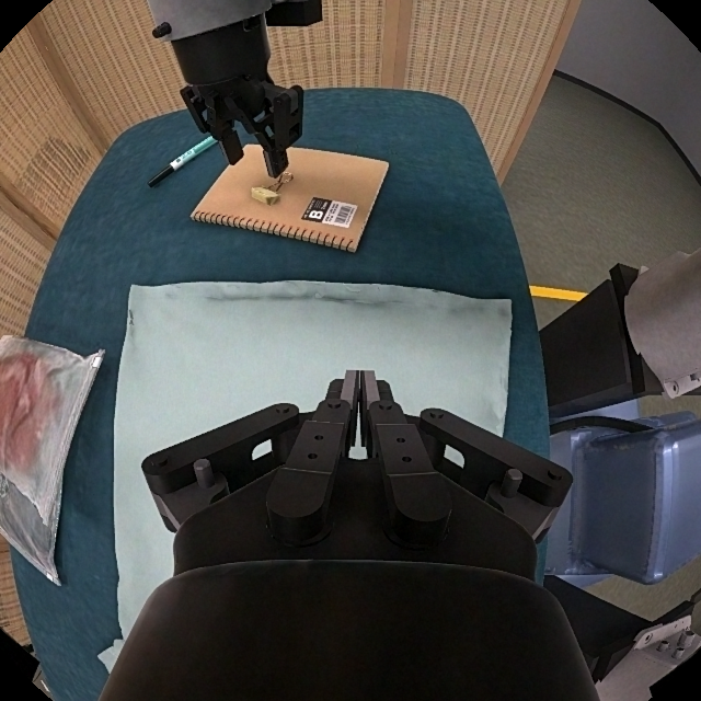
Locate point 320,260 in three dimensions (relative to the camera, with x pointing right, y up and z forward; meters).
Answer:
(-0.031, 0.093, 0.317)

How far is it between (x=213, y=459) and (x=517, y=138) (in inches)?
50.83

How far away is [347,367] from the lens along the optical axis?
0.27 metres

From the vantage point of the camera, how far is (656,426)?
0.30 meters

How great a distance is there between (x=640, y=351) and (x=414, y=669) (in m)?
0.42

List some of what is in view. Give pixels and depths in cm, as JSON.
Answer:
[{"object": "brown spiral notebook", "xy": [321, 196], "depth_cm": 33.4}, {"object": "zip bag", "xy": [31, 367], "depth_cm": 24.0}]

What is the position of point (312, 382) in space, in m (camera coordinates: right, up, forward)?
(-0.032, -0.027, 0.266)

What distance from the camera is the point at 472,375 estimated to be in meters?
0.27

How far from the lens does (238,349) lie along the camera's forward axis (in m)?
0.28

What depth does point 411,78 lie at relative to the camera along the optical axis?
27.93 inches

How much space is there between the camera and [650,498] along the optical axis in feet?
0.74

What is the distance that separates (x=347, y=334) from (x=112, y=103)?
1.17 meters

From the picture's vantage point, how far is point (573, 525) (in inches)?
14.04

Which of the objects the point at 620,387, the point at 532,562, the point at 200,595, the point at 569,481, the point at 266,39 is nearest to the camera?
the point at 200,595

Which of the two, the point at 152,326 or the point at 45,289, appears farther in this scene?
the point at 45,289

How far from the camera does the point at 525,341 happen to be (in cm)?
28.9

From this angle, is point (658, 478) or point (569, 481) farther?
point (658, 478)

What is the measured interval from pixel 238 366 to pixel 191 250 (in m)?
0.17
